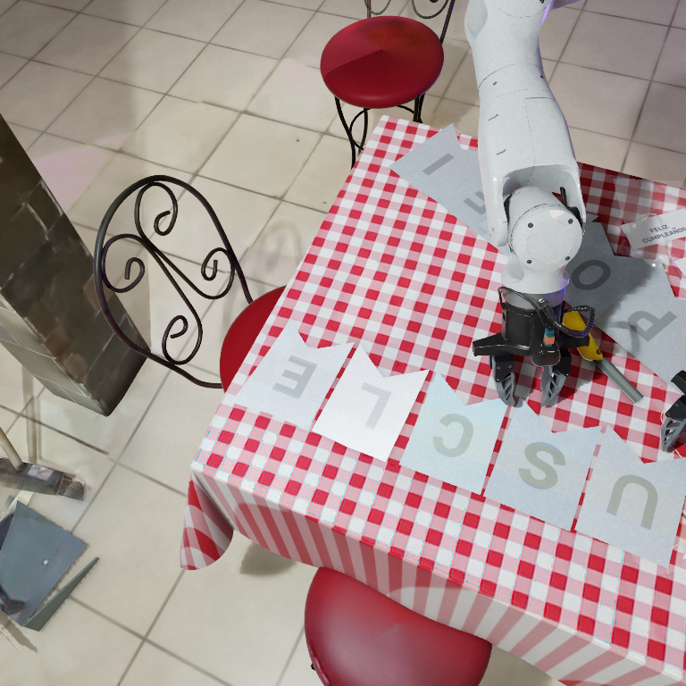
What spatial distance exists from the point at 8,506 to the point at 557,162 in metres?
1.63

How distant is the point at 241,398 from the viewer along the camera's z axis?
1.00 metres

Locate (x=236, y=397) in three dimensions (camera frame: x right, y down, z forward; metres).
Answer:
(-0.158, 0.081, 1.006)

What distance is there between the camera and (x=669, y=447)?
89.9 centimetres

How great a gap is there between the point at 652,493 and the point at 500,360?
264 millimetres

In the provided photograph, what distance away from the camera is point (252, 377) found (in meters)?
1.02

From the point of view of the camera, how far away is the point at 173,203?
1.29 m

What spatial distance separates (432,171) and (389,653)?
2.651 feet

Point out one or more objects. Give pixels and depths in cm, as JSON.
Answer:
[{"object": "pale grey pennant", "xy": [298, 382], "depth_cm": 101.1}, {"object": "grey long-handled dustpan", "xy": [23, 532], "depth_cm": 174.0}, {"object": "white pennant", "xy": [375, 402], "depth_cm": 98.5}]

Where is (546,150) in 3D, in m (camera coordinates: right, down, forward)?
(0.235, -0.223, 0.786)

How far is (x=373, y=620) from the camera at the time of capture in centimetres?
107.8

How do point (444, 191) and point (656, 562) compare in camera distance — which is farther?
point (444, 191)

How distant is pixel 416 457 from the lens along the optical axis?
3.078 ft

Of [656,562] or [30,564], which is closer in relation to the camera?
[656,562]

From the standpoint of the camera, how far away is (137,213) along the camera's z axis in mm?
1213

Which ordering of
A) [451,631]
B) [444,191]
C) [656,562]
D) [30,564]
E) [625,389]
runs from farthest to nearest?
[30,564]
[444,191]
[451,631]
[625,389]
[656,562]

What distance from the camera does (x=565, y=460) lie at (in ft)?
3.02

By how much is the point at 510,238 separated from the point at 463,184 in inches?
17.02
